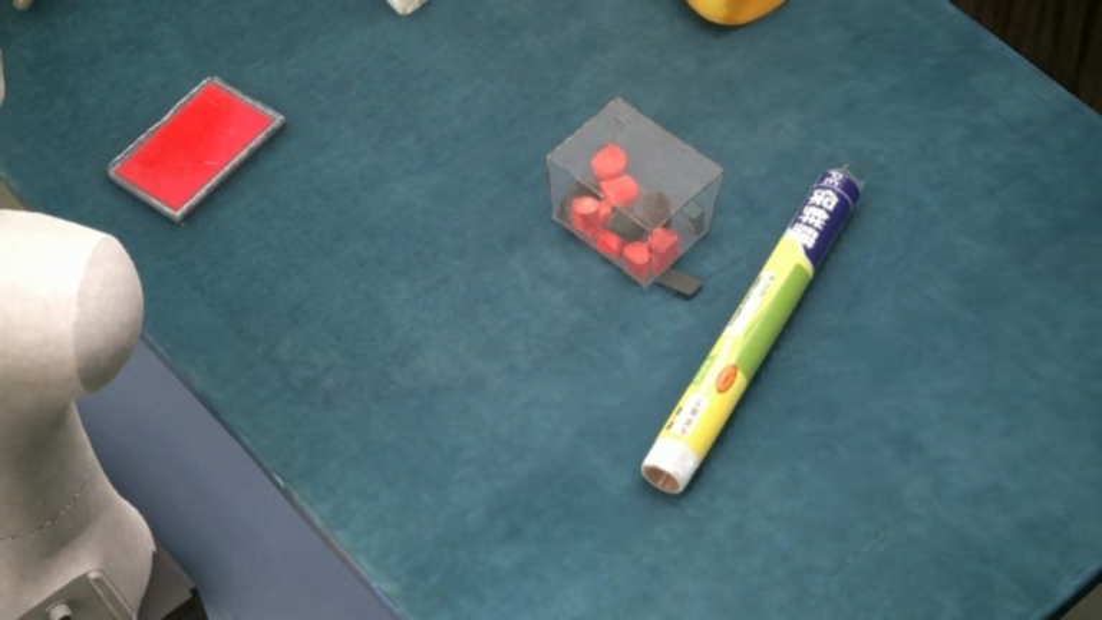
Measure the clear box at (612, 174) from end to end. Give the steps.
True span ≈ 12.9 cm
Edges: (566, 139), (698, 239)
Span in pixels = √((698 − 566)² + (239 − 139)²) = 166 px
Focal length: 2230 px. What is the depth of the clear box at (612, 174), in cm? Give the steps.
Distance = focal length × true span ÷ span in pixels = 2230 × 12.9 ÷ 166 = 173.3 cm
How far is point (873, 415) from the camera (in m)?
1.643
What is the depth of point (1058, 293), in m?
1.698
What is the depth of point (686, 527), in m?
1.595
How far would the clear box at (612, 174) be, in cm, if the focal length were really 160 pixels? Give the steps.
Distance = focal length × true span ÷ span in pixels = 160 × 12.9 ÷ 166 = 12.4 cm
